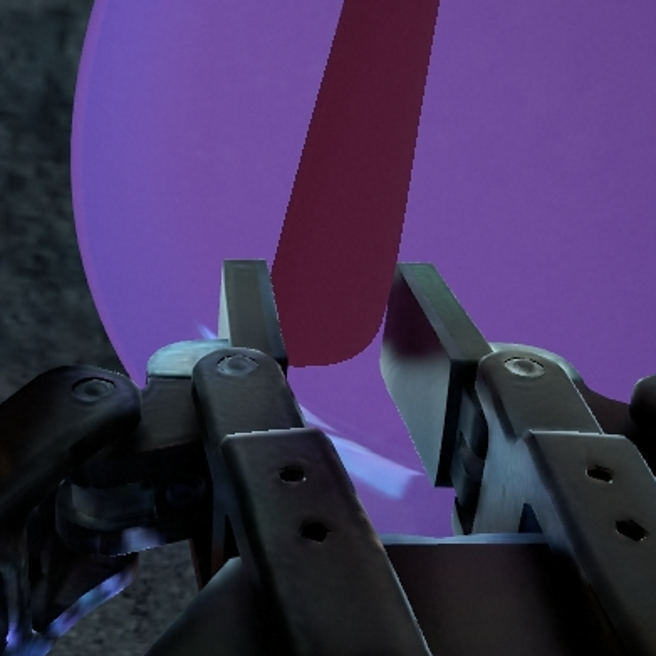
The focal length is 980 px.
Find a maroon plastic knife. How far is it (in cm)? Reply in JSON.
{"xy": [396, 4], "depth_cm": 12.1}
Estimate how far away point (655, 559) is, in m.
0.086
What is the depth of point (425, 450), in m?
0.147
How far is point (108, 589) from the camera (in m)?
0.122
